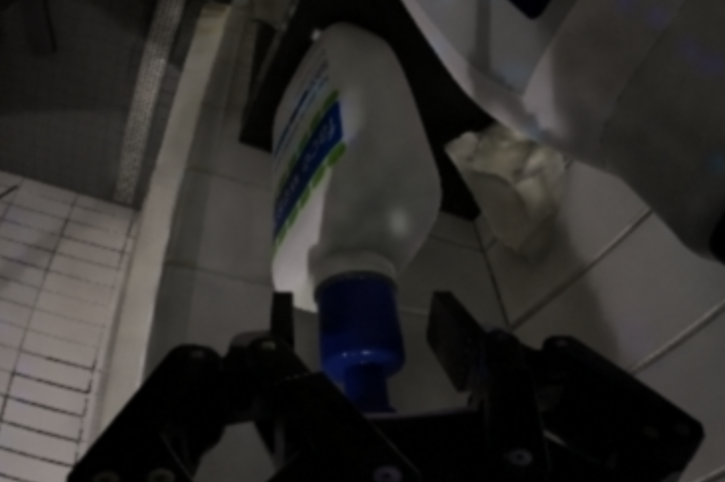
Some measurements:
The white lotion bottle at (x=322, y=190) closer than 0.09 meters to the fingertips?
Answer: Yes.
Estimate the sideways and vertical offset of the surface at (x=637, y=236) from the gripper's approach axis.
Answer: The alignment correction needed for the surface at (x=637, y=236) in gripper coordinates is 0.174 meters right and 0.016 meters up.
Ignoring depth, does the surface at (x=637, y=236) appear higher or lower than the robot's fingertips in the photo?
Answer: The surface at (x=637, y=236) is higher in the photo.
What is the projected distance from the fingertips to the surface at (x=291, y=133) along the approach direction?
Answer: Something like 0.082 meters.
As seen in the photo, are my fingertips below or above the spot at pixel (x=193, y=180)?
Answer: In the photo, the fingertips are below the spot at pixel (x=193, y=180).
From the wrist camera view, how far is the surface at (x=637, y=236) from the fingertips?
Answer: The fingertips are 0.180 meters from the surface at (x=637, y=236).
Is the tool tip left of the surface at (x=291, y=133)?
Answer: No.
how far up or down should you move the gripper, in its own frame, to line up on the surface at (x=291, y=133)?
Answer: In the gripper's frame, the vertical correction needed to align with the surface at (x=291, y=133) is 0.063 meters up.
